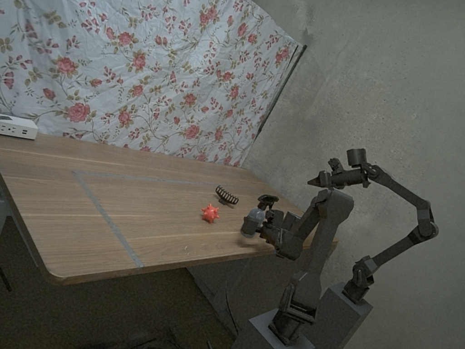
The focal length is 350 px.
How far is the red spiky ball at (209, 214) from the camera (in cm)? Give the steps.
True size ~ 7.1 cm
Opposite edges: (209, 203), (210, 223)
Size in pixels = sqrt((210 - 209)**2 + (223 - 203)**2) = 20 px
Distance = focal length * true size / size in pixels = 350 * 7.1 / 20 = 124.2 cm
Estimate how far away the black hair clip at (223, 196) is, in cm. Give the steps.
True size ~ 10.6 cm
Opposite edges: (215, 190), (235, 204)
Size in pixels = sqrt((235 - 215)**2 + (204 - 190)**2) = 24 px
Distance = focal length * true size / size in pixels = 350 * 10.6 / 24 = 154.6 cm
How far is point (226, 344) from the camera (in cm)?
204.8
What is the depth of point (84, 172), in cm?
118.2
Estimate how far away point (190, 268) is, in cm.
252.3
